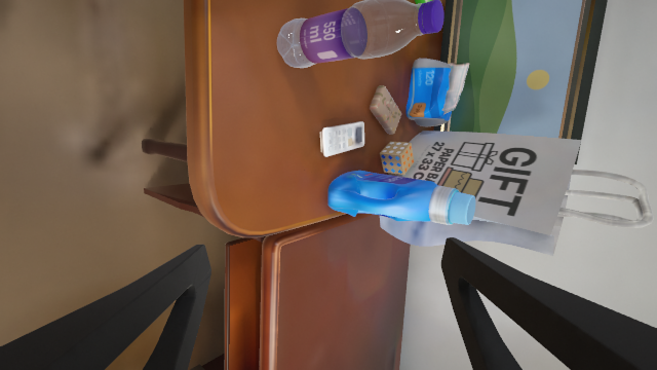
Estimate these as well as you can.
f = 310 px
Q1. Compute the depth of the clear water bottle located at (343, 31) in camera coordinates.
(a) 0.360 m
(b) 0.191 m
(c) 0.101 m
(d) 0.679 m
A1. (a) 0.360 m

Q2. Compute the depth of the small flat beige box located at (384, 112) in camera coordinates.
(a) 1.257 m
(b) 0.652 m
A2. (b) 0.652 m

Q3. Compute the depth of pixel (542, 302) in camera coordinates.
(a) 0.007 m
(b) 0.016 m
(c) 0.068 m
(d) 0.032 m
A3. (c) 0.068 m

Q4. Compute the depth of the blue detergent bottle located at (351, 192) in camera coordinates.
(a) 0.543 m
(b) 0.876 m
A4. (a) 0.543 m

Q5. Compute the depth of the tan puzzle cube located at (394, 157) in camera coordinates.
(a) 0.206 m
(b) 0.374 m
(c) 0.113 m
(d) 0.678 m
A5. (d) 0.678 m

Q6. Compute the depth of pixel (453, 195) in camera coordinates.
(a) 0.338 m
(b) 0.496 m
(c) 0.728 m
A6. (b) 0.496 m

